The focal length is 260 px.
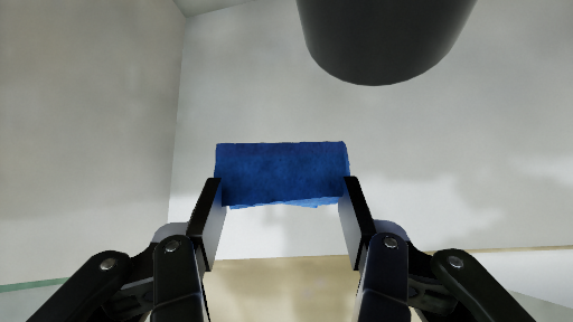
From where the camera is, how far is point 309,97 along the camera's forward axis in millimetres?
518

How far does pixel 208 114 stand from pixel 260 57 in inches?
6.57

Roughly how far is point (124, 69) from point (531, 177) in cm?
66.6

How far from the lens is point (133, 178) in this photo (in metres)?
0.441

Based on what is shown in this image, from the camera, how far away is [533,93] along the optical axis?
42.7cm

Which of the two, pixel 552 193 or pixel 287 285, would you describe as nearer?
pixel 552 193

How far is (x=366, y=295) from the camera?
0.066m

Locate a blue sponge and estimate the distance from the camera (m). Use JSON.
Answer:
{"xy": [287, 166], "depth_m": 0.122}

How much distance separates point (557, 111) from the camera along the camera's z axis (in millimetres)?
411

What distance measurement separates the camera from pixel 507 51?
45.5cm

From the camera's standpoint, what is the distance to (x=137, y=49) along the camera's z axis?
0.484 metres

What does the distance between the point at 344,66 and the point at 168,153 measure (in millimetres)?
412

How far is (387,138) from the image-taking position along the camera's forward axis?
1.509ft

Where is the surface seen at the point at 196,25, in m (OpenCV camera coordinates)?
(-0.221, -0.334, 0.649)

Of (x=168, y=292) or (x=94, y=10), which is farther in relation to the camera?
(x=94, y=10)

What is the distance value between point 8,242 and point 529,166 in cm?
66.8

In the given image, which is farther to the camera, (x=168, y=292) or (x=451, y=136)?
(x=451, y=136)

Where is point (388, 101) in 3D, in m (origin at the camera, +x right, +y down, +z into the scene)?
(0.186, -0.108, 0.479)
